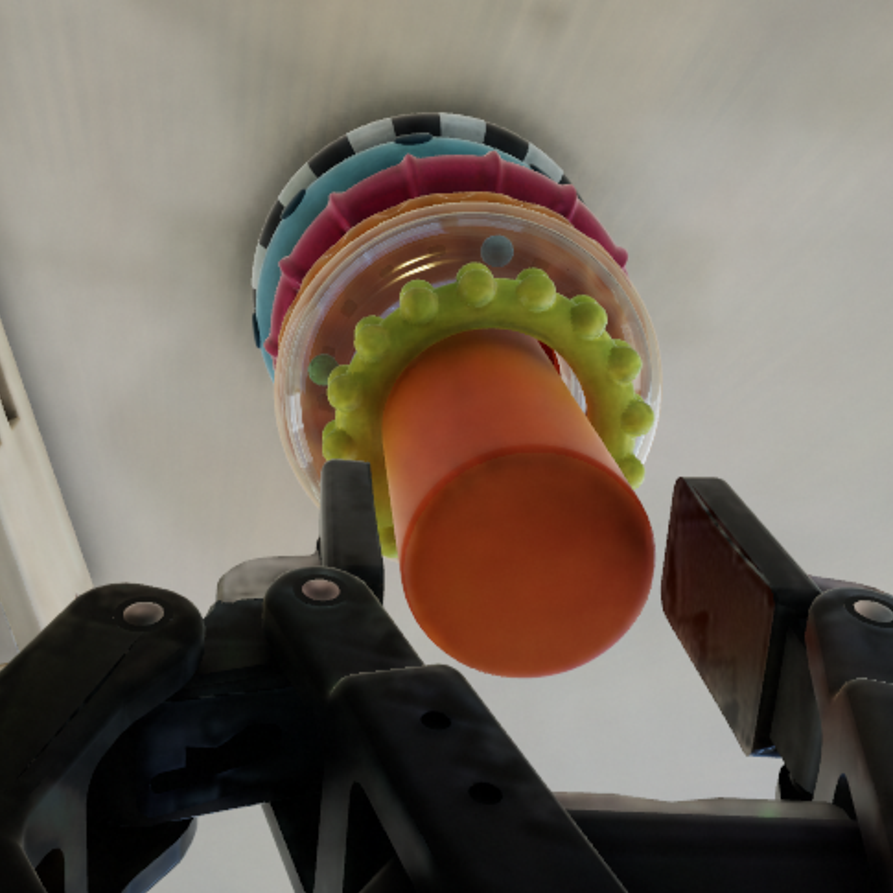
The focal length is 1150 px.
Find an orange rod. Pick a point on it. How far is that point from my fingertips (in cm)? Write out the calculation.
Where the fingertips would meet: pixel (513, 520), depth ≈ 17.1 cm
Orange rod: pixel (498, 470), depth ≈ 17.1 cm
Forward = object depth − fingertip depth = 17.1 − 17.1 = 0.0 cm
Right of the fingertips ≈ -0.2 cm
Down from the fingertips ≈ -0.8 cm
Straight-line distance = √(forward² + right² + down²) = √(0.0² + (-0.2)² + (-0.8)²) = 0.8 cm
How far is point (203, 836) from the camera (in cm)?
41.5
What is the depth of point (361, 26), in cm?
34.2
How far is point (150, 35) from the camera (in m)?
0.343
